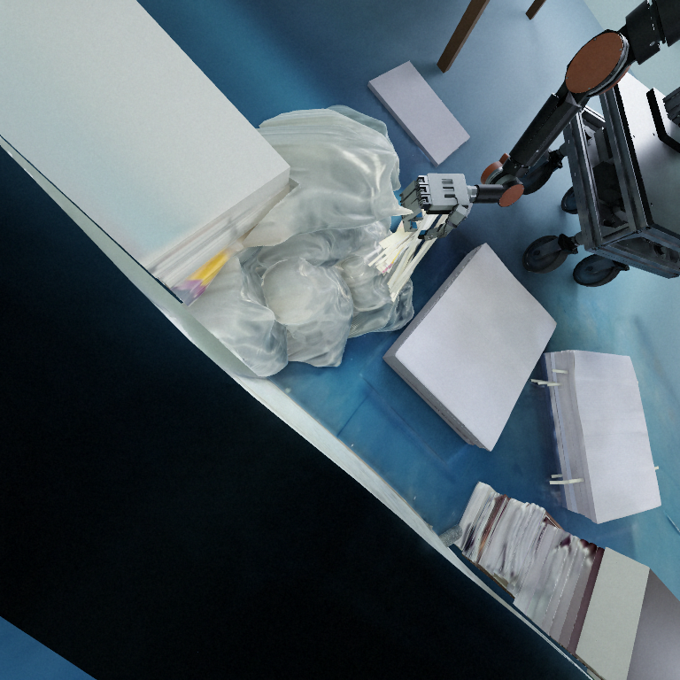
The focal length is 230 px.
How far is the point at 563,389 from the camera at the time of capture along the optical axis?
826 millimetres

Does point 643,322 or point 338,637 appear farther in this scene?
point 643,322

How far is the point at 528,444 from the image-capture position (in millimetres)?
806

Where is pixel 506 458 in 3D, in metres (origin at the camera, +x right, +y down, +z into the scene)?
(0.563, 0.399, 0.766)

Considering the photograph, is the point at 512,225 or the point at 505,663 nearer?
the point at 505,663

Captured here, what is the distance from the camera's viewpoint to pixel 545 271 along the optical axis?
88.7 centimetres

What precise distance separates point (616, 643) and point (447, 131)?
147.1cm

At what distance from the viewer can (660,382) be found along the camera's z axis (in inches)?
45.37

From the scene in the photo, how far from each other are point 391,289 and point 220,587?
780 mm

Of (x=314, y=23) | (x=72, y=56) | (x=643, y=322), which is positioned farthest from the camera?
(x=643, y=322)

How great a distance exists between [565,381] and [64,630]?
1.42 m

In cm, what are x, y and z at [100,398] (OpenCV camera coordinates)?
(-49.1, 12.1, 46.6)

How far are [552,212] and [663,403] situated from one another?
109.6 centimetres

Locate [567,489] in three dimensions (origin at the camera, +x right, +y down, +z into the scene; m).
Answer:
(0.800, 0.523, 0.796)

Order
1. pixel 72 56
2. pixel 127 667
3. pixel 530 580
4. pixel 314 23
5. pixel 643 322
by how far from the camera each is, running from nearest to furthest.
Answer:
pixel 72 56
pixel 127 667
pixel 530 580
pixel 314 23
pixel 643 322

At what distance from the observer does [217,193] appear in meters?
0.35

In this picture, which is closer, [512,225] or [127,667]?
[127,667]

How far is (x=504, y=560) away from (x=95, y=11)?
4.192 ft

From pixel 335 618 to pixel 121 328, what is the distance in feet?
2.69

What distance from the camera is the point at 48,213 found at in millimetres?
490

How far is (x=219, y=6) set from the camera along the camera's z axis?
28.11 inches

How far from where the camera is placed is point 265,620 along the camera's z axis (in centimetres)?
48.8

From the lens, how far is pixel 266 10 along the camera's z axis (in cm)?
77.0
